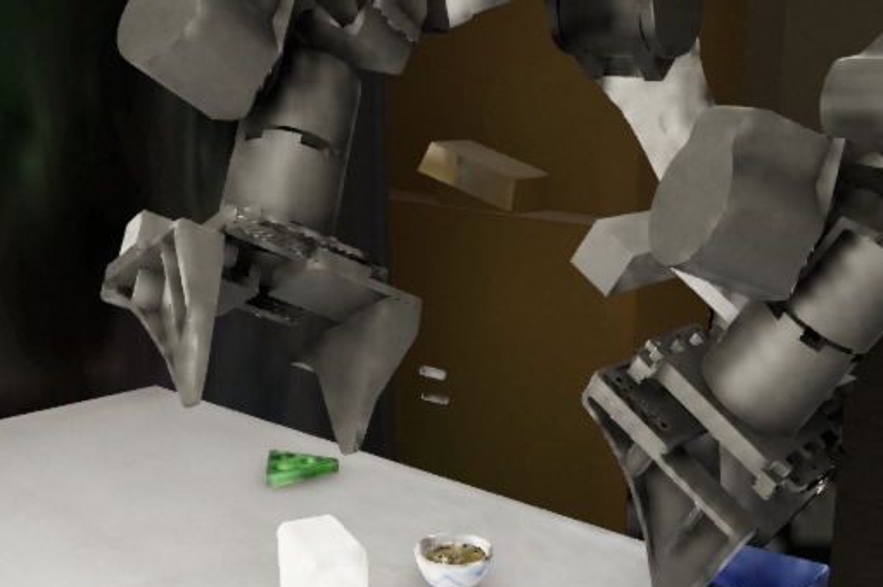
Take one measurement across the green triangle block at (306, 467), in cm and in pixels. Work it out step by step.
Real size: about 4.8 cm
Edge pixels: (266, 467), (338, 467)
Size in the image = 338 - 266 = 72 px
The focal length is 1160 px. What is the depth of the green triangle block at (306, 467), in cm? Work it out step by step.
Distance = focal length * real size / size in the image = 1160 * 4.8 / 72 = 77.3 cm
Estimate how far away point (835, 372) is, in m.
0.516
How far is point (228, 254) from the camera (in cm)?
55.1
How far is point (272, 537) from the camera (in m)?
0.691
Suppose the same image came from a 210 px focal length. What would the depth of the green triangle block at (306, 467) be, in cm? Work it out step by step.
Distance = focal length * real size / size in the image = 210 * 4.8 / 72 = 14.0 cm
